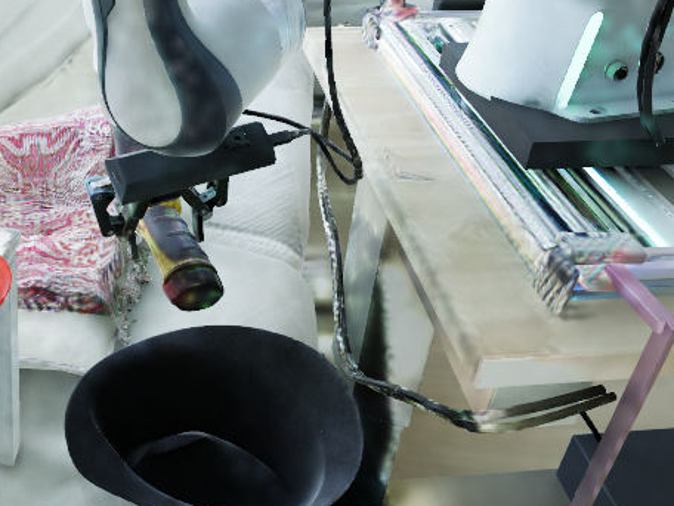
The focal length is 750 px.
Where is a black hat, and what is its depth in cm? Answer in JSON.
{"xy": [189, 403], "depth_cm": 78.3}
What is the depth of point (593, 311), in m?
0.502
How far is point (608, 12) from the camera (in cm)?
57.2
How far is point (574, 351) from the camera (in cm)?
47.1
